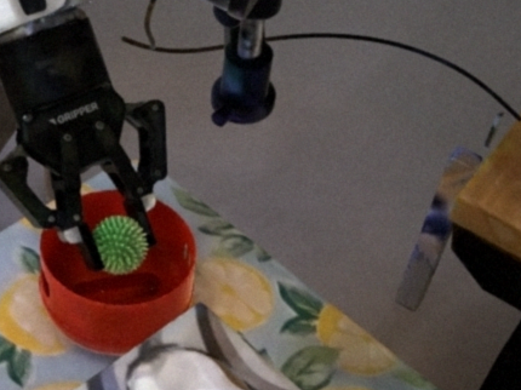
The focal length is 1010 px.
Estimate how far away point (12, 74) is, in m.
0.69
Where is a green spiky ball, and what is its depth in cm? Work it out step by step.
Pixel: (121, 251)
Endpoints: (113, 216), (131, 272)
Size in the image = sqrt((131 - 113)^2 + (272 - 216)^2) = 59 px
True size: about 4.3 cm
Depth = focal length * true size / size in the image = 1010 * 4.3 / 59 = 73.6 cm
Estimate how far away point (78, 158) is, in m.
0.72
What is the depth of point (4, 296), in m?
0.82
